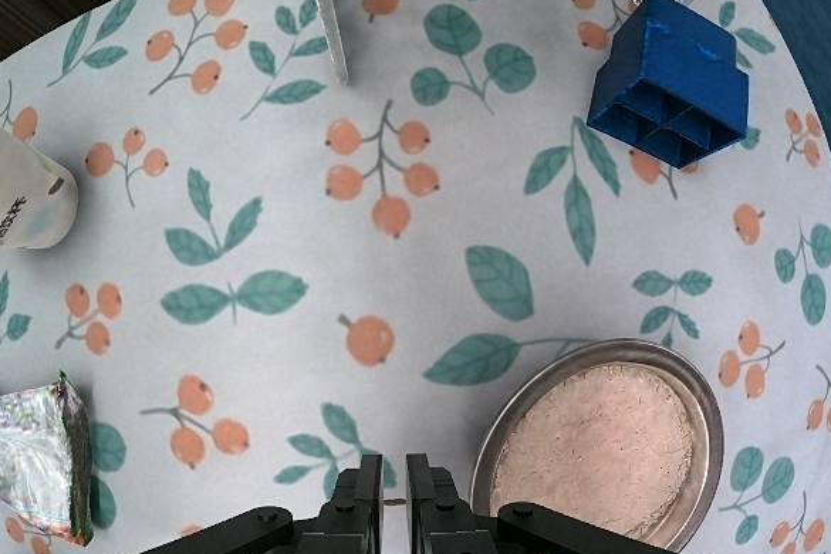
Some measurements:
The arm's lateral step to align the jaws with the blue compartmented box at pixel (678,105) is 14 cm to the right.
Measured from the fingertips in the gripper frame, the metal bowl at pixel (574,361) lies 8 cm to the right, 3 cm up and 5 cm forward.
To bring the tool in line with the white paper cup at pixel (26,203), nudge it left.
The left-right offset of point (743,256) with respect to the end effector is 21 cm to the right.
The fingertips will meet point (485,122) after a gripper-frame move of 5 cm to the right, 15 cm up and 9 cm forward.
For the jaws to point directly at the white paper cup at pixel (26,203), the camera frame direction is up.
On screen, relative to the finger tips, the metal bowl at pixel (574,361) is higher.
